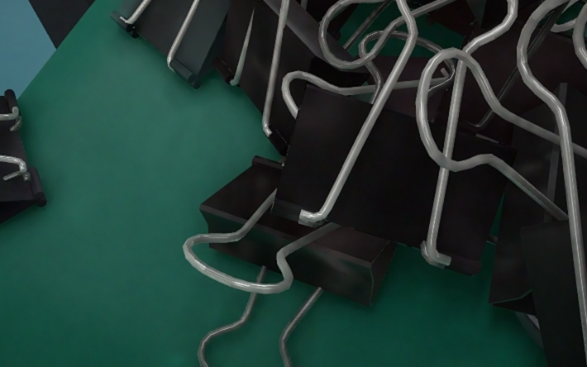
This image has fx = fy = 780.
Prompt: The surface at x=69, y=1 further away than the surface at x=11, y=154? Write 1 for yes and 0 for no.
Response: 1

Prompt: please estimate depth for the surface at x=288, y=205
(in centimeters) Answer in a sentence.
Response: It's 14.3 centimeters away.

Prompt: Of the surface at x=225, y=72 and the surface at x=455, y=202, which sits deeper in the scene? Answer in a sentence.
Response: The surface at x=225, y=72 is deeper.

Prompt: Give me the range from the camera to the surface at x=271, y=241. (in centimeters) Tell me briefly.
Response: 16.3 centimeters or so.

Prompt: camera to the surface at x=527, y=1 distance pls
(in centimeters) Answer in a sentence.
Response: It's roughly 14.5 centimeters from the lens.

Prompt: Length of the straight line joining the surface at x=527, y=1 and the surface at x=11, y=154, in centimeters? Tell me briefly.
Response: Looks like 13.2 centimeters.

